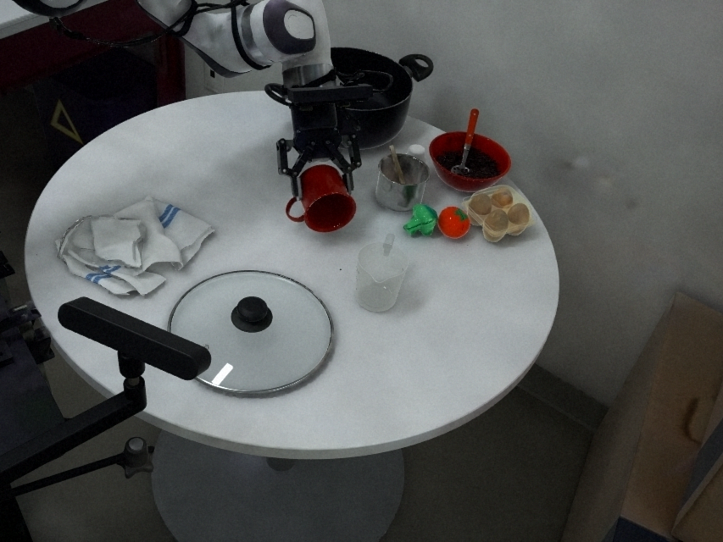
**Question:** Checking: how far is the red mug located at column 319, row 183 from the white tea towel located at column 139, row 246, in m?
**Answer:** 0.31 metres

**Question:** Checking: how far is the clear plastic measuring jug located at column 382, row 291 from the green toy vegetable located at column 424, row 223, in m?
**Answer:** 0.22 metres

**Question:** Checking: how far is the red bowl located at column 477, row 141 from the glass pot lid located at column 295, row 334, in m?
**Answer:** 0.64 metres

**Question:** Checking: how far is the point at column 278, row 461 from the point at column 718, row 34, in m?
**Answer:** 1.28 metres

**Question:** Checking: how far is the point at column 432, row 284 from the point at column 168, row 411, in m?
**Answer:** 0.49 metres

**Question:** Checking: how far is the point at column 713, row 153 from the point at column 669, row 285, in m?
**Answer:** 0.34 metres

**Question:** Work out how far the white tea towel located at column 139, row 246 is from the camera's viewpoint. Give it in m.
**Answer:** 1.29 metres

